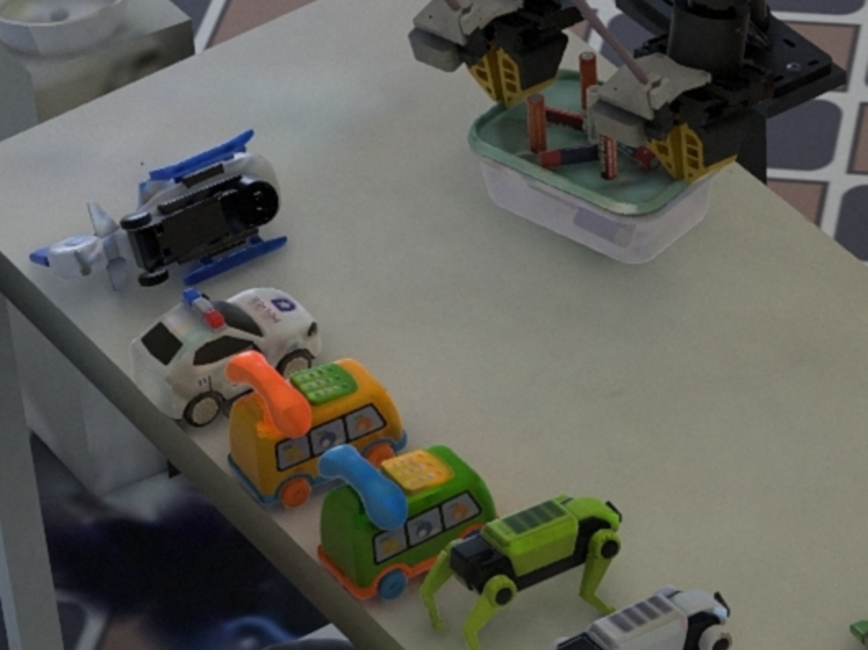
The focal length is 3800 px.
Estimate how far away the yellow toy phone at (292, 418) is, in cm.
270.8
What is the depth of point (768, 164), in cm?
426.6
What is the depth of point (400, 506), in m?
2.580
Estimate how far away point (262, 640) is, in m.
3.696
